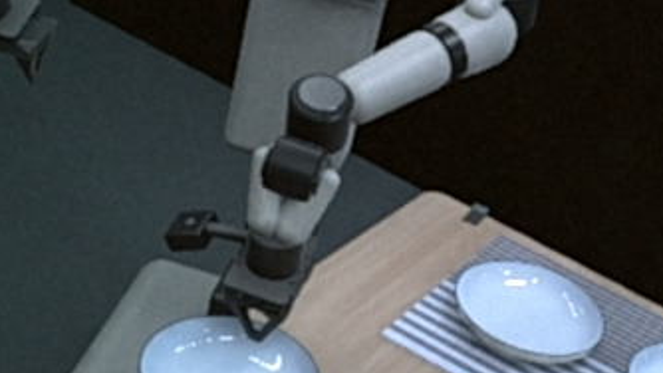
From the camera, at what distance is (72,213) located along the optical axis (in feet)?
8.995

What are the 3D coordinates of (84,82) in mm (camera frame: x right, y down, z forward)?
(-593, -252, 3218)

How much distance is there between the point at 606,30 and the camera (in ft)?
8.522

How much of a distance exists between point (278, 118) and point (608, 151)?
1110 mm

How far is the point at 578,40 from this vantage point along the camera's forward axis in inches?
104.54

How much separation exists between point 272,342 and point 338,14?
516mm

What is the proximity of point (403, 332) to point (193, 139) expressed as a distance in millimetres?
1681

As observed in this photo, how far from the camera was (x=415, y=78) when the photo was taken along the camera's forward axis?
1314mm

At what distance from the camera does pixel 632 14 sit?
99.45 inches

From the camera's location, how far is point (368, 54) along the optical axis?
175.8 centimetres

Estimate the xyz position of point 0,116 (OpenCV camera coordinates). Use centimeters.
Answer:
(-73.6, -15.9, 300.8)

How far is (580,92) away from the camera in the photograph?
8.901ft

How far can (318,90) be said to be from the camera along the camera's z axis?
4.160ft

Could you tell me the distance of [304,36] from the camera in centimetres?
174.5

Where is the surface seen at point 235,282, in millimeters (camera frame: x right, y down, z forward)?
(-92, 93, 1290)
